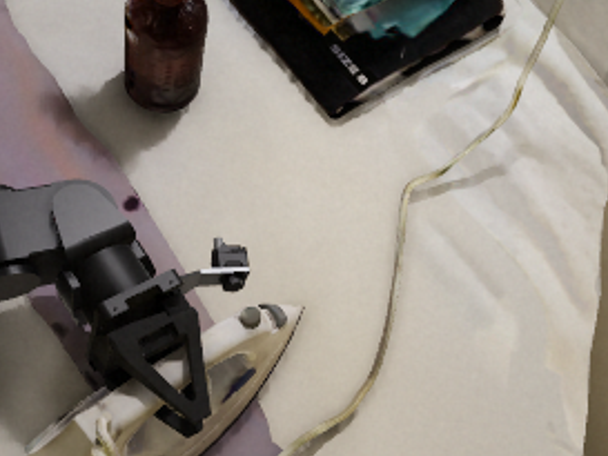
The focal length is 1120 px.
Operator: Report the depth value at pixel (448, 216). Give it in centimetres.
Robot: 105.4
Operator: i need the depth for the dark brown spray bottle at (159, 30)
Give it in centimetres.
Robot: 94.1
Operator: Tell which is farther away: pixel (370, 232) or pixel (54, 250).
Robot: pixel (370, 232)
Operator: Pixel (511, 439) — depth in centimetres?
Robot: 97.2
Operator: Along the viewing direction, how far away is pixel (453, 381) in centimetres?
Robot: 98.7
